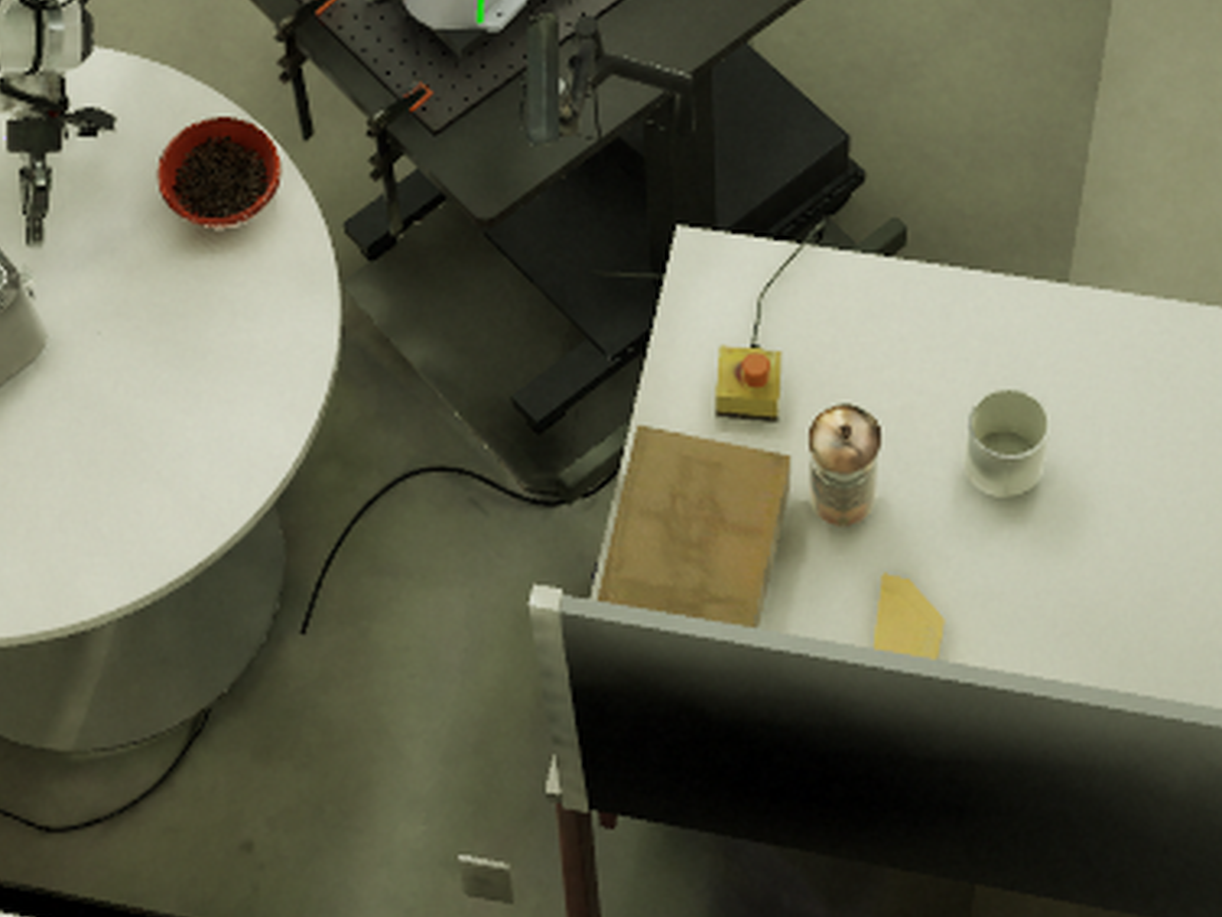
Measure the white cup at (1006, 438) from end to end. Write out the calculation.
Real span ≈ 13.9 cm
Opposite edges: (997, 496), (1015, 387)
Span in pixels = √((1015 - 997)² + (496 - 387)²) = 110 px
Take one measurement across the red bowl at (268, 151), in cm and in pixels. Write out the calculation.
Real span ≈ 16.2 cm
Opposite edges: (159, 169), (279, 169)
Span in pixels = 279 - 159 = 120 px
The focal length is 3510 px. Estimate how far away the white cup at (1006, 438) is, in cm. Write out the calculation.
Distance from the camera = focal length · real span / span in pixels = 3510 · 13.9 / 110 = 443.5 cm
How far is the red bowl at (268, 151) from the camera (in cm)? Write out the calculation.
Distance from the camera = focal length · real span / span in pixels = 3510 · 16.2 / 120 = 473.9 cm
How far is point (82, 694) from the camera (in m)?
5.177
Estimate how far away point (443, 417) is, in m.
5.375
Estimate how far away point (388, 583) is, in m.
5.239
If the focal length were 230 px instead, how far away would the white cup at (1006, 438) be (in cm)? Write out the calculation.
Distance from the camera = focal length · real span / span in pixels = 230 · 13.9 / 110 = 29.1 cm
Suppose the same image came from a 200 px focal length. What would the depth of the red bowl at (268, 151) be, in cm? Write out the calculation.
Distance from the camera = focal length · real span / span in pixels = 200 · 16.2 / 120 = 27.0 cm
